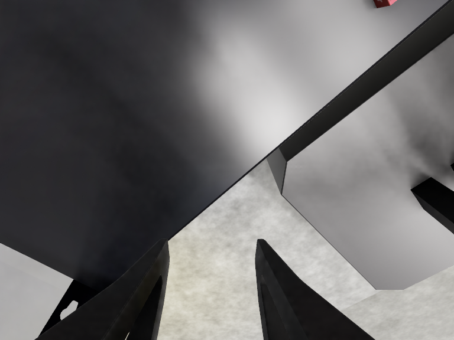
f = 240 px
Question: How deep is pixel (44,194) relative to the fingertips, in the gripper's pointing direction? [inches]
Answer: about 3 in

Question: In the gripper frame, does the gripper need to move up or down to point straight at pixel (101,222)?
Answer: down

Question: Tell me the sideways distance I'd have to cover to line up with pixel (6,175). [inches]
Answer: 6 in to the left

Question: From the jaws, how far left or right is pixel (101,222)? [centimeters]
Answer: 10 cm to the left

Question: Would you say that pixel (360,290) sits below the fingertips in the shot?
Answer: yes

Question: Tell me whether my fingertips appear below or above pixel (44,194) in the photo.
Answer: below

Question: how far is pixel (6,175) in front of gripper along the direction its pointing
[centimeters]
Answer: about 8 cm

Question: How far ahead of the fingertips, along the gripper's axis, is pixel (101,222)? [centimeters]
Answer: about 8 cm

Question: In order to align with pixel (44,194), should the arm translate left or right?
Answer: left

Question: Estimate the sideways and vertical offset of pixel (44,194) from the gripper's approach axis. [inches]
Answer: 5 in to the left and 1 in down

